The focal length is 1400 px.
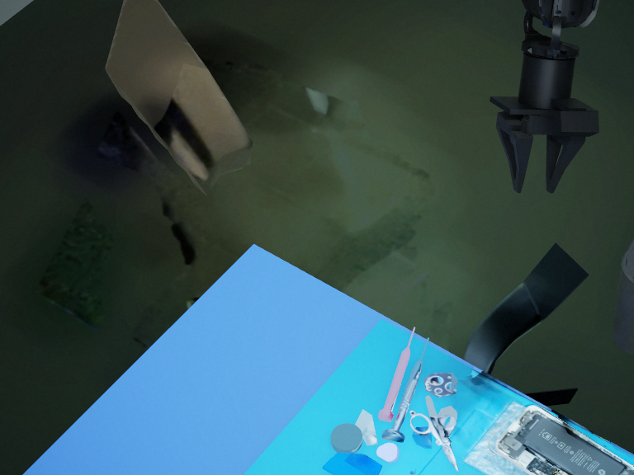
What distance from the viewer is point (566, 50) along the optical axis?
4.900 feet

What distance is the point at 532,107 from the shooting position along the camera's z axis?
59.94 inches

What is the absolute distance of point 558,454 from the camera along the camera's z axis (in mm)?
1454

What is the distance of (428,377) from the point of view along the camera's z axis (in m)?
1.539

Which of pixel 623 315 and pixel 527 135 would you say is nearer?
pixel 527 135

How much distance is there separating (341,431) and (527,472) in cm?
19.9

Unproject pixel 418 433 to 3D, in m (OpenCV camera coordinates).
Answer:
(0.108, 0.208, 1.489)

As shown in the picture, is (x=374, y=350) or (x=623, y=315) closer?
(x=374, y=350)

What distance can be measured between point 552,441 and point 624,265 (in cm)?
89.6

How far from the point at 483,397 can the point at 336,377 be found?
0.163m

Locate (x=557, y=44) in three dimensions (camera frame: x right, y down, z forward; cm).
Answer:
(25.5, -20.4, 148.6)

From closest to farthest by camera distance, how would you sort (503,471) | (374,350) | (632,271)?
(503,471) → (374,350) → (632,271)

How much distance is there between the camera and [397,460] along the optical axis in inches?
58.11

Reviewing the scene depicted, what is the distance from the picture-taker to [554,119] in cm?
146.8

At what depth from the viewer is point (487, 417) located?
1503mm

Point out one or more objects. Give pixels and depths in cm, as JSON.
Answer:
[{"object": "round grey container", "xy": [344, 441], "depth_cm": 148.4}, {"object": "silver screwdriver", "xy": [395, 435], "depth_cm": 148.2}, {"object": "pale angular fragment", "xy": [364, 416], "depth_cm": 151.2}, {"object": "silver scissors", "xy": [432, 425], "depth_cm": 149.4}]

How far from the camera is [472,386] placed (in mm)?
1531
